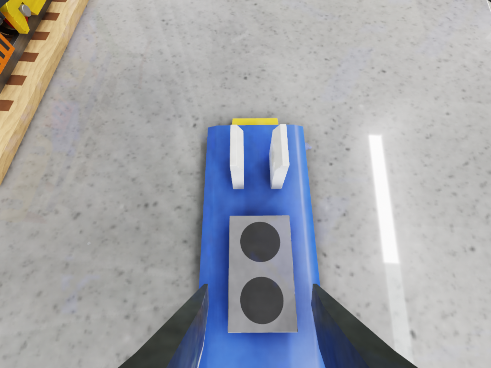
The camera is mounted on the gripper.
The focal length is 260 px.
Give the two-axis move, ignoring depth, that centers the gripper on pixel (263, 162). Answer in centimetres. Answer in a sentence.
Before approaching pixel (263, 162), the arm must first move 0.5 cm to the right and 4.1 cm up.

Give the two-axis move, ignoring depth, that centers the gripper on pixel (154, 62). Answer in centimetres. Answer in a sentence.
Before approaching pixel (154, 62), the arm must first move 7.6 cm to the left and 10.3 cm up.

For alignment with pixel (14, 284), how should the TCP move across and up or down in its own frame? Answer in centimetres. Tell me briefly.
Go 13.0 cm to the left and 2.0 cm down.

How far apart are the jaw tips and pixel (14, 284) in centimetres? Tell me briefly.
Pixel (14, 284) lies roughly 13.6 cm from the fingertips.

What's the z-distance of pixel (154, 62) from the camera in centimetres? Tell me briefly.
The camera depth at pixel (154, 62) is 20.1 cm.

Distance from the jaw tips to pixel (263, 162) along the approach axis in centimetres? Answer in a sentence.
In the gripper's forward direction, the gap from the tips to pixel (263, 162) measures 6.1 cm.

